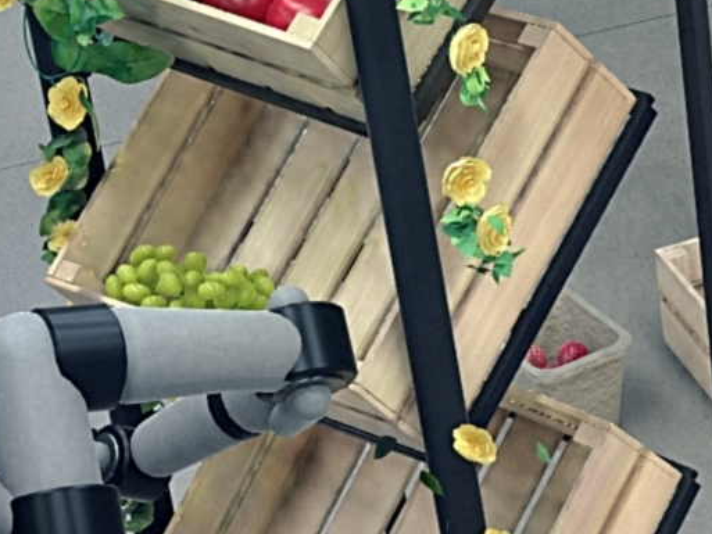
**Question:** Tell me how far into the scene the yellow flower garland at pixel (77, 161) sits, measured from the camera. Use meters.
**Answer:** 3.84

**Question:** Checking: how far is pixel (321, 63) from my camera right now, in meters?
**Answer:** 3.41

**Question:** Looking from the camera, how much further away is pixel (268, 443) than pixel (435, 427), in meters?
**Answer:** 0.54

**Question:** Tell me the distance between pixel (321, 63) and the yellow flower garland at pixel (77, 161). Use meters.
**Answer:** 0.50

